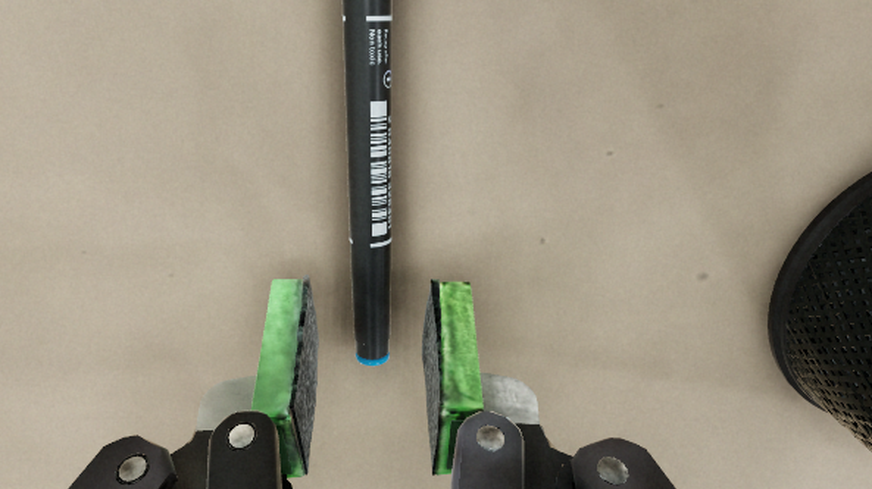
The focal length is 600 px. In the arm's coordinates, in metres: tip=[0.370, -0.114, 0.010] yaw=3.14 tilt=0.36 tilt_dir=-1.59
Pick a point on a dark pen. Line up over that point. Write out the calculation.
Dark pen: at (369, 110)
Going straight down, the gripper lands at: (370, 304)
Gap right in the picture: about 0.001 m
Gap up in the picture: about 0.048 m
Picture right, in the arm's axes = (cos(yaw), sin(yaw)) = (cos(3.14), sin(3.14)) = (-1.000, 0.002)
Picture up, in the arm's axes = (-sin(yaw), cos(yaw)) = (-0.002, -1.000)
Move = gap right * picture right + gap up * picture up = 0.001 * (-1.000, 0.002) + 0.048 * (-0.002, -1.000) = (-0.001, -0.048) m
New position = tip + move = (0.370, -0.114) + (-0.001, -0.048) = (0.369, -0.162) m
Length of the move = sqrt((-0.001)^2 + (-0.048)^2) = 0.048 m
Already lined up (within 0.02 m)? 0.048 >= 0.02, so no
